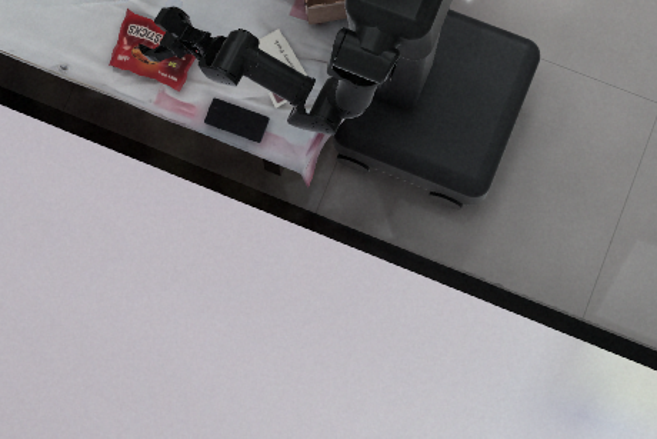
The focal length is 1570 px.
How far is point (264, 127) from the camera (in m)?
4.026
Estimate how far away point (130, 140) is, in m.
4.564
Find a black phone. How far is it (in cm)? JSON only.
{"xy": [230, 120], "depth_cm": 403.6}
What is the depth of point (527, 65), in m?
4.304
